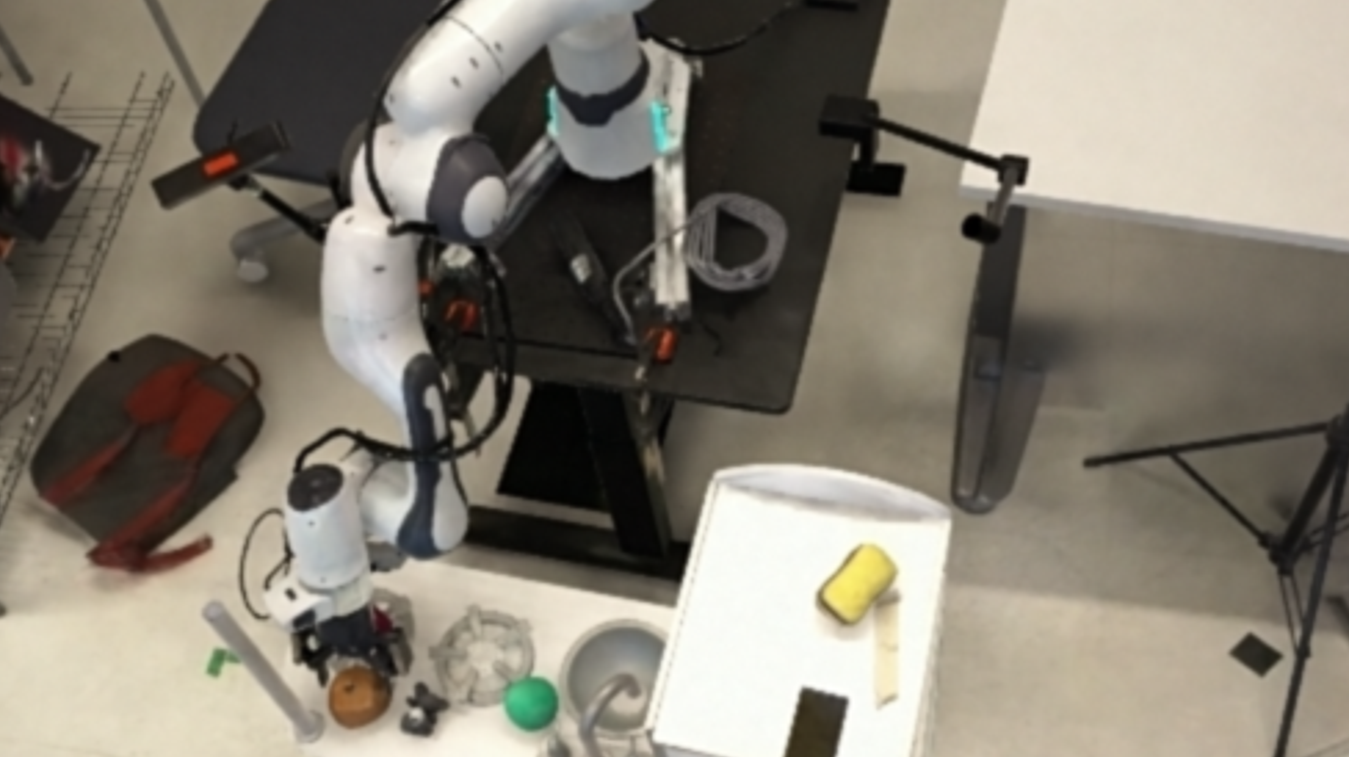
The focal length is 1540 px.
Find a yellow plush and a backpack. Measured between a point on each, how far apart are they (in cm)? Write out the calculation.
Yellow plush: pixel (847, 592), depth ≈ 152.2 cm
Backpack: pixel (106, 448), depth ≈ 277.0 cm
Difference in the image plane ≈ 110.5 cm
Depth difference = 277.0 − 152.2 = 124.8 cm
Distance = √(difference in the image plane² + depth difference²) = √(110.5² + 124.8²) = 166.7 cm
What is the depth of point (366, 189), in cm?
172.6
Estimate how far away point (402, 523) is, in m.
1.80
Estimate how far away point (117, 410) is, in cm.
278.4
